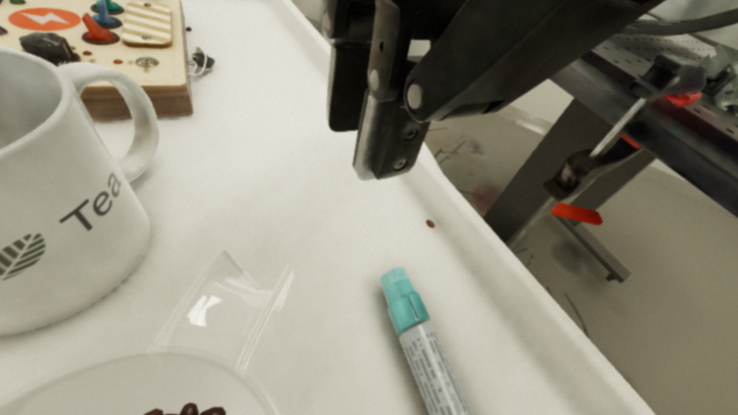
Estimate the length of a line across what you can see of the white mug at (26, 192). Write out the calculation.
Real span ≈ 12.0 cm
Edge pixels: (26, 52), (26, 331)
Span in the image = 331 - 52 = 279 px
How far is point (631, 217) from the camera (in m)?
1.572
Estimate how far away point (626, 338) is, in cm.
106.5
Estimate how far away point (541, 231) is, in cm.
132.1
